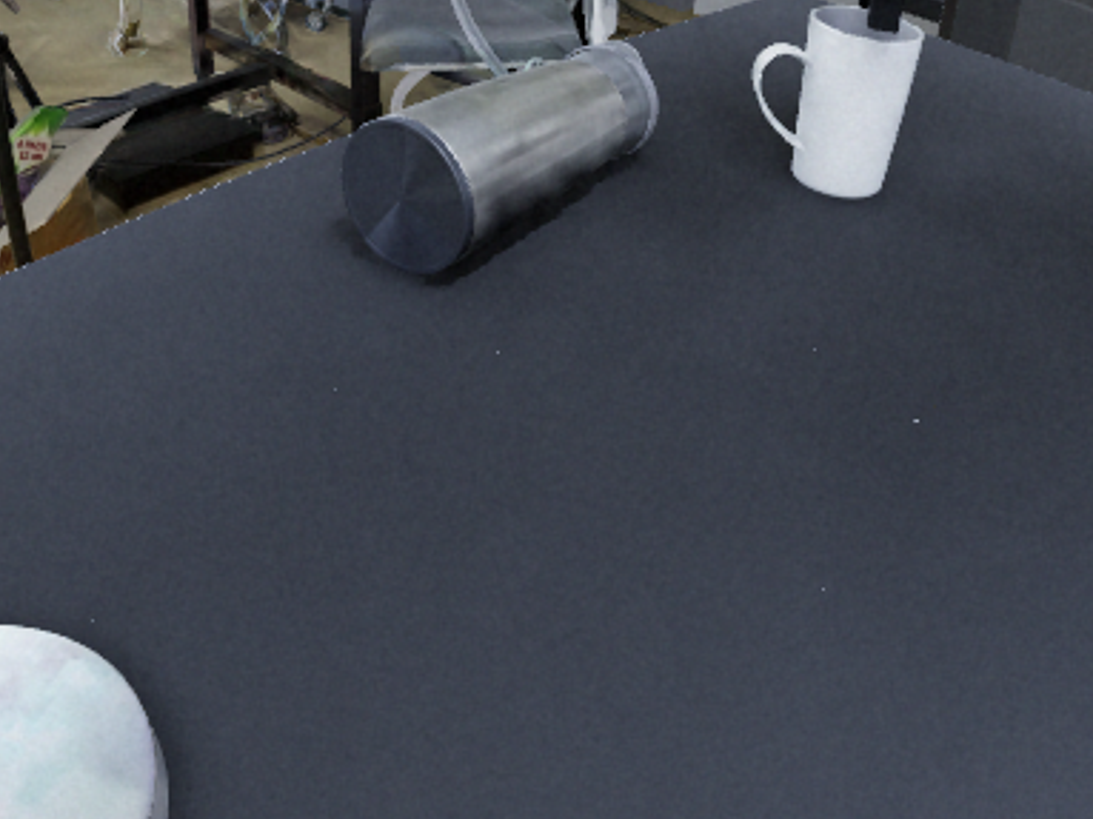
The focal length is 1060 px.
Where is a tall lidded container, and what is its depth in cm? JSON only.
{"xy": [418, 224], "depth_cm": 60.9}
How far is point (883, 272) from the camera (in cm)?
67.8
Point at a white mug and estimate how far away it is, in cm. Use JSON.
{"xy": [846, 52], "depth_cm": 69.7}
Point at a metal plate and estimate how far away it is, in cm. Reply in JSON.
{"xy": [35, 783], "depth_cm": 31.5}
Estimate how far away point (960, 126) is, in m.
0.91
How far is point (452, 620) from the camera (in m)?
0.42
